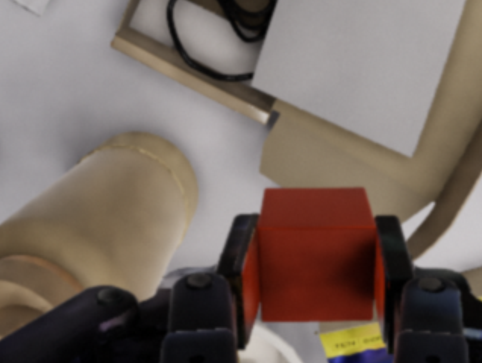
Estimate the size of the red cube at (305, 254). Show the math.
Physical span ≈ 3.0 cm
Endpoints: (258, 254), (375, 254)
Span in pixels = 375 − 258 = 117 px
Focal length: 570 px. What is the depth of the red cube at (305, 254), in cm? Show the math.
Depth = focal length × physical span / span in pixels = 570 × 3.0 / 117 = 14.6 cm
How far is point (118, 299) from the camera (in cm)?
10.1
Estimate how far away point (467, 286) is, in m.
0.118
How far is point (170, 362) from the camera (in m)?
0.078
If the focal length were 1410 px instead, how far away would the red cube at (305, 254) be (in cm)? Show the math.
Depth = focal length × physical span / span in pixels = 1410 × 3.0 / 117 = 36.2 cm
